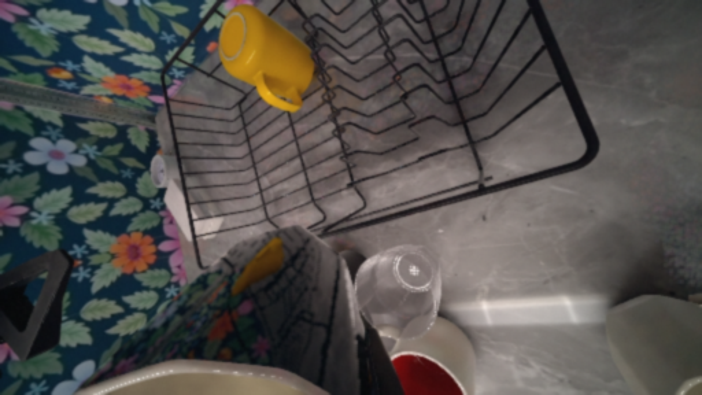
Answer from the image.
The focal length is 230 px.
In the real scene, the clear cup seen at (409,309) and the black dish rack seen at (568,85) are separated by 238 millimetres, point to point.
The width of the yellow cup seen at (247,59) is 81 millimetres.
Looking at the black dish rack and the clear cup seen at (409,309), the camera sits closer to the black dish rack.
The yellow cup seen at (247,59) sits 264 millimetres from the camera.
